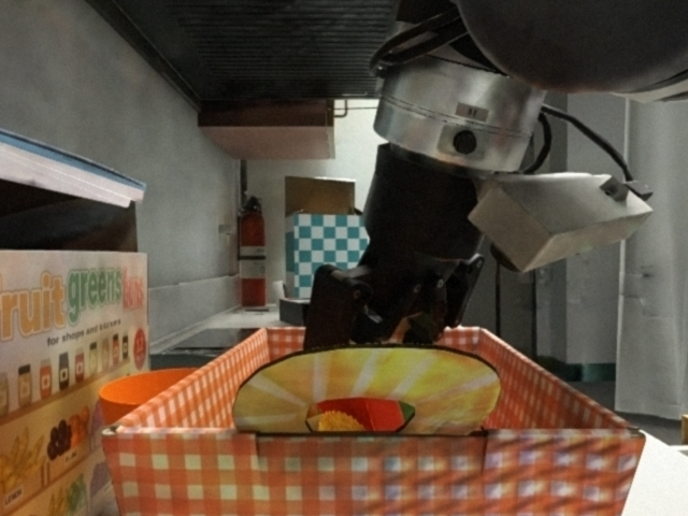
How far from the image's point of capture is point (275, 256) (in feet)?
6.335

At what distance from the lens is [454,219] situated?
0.294m

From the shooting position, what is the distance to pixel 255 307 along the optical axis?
1.728m

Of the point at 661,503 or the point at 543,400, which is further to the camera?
the point at 661,503

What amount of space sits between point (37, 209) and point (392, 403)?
32.5cm

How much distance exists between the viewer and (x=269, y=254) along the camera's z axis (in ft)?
6.335

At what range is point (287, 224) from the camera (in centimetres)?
167.8

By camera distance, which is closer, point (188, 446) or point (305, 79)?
point (188, 446)

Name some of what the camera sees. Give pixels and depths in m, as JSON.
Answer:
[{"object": "red fire extinguisher", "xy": [253, 262], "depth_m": 1.767}]

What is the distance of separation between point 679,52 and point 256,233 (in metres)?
1.666

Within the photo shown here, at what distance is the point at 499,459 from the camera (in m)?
0.172

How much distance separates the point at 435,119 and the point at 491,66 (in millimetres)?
35

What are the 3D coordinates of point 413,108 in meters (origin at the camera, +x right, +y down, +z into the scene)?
(0.035, -0.075, 0.276)

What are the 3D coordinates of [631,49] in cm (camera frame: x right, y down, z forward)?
(7.9, -5.7, 14.9)

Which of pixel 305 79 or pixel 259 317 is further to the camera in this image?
pixel 259 317

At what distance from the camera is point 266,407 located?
0.167 metres

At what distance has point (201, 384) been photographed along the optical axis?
262 millimetres

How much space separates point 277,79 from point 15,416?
3.598 ft
